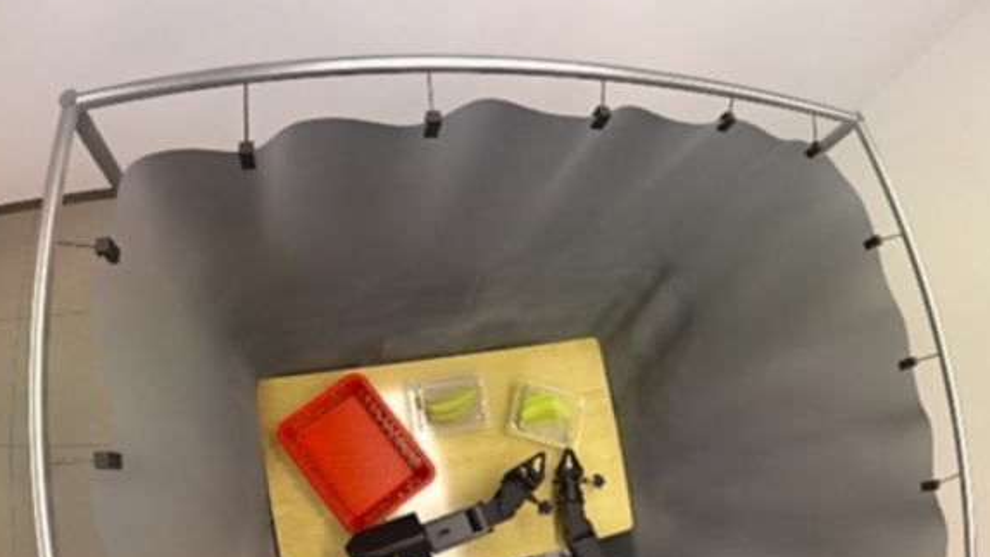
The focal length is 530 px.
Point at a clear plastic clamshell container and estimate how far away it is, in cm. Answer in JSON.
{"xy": [557, 419], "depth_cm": 138.0}
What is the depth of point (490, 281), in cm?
107.9
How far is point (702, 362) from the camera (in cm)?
104.7
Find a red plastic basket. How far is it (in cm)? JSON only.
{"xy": [369, 414], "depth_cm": 141.1}
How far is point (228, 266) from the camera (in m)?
0.745
